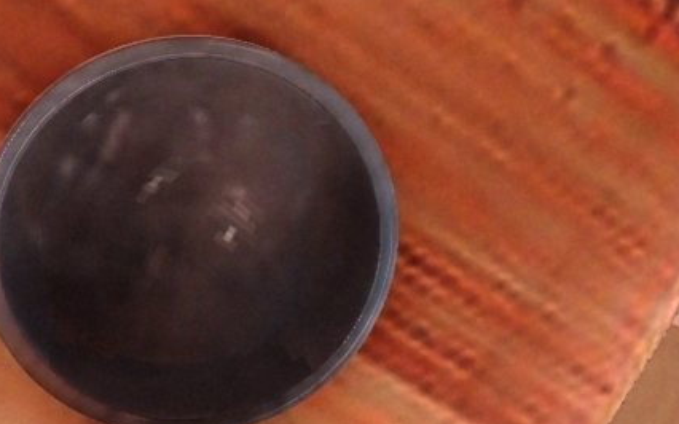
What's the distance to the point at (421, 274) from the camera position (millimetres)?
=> Approx. 135 millimetres
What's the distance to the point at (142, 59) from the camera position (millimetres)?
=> Approx. 106 millimetres
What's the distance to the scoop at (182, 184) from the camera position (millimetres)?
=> Approx. 126 millimetres
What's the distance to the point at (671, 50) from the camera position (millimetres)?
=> Approx. 139 millimetres
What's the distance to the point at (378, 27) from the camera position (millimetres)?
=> Approx. 132 millimetres
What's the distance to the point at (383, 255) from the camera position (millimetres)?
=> Approx. 115 millimetres
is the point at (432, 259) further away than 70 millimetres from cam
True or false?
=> True
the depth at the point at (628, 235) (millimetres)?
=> Approx. 140 millimetres
